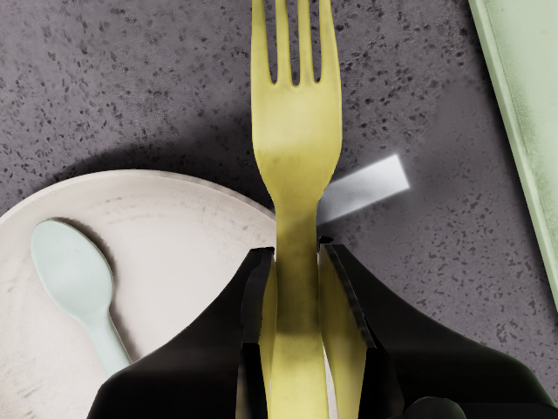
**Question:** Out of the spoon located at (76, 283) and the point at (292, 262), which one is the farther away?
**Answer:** spoon located at (76, 283)

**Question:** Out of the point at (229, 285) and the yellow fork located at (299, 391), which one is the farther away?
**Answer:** yellow fork located at (299, 391)

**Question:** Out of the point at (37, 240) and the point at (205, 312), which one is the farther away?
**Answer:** point at (37, 240)

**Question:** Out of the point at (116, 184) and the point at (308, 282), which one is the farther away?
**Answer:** point at (116, 184)

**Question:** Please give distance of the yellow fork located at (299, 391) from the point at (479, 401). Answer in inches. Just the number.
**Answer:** 3.5

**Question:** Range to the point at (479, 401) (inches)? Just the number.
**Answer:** 2.0

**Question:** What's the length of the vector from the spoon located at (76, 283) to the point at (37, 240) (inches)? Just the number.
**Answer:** 1.1

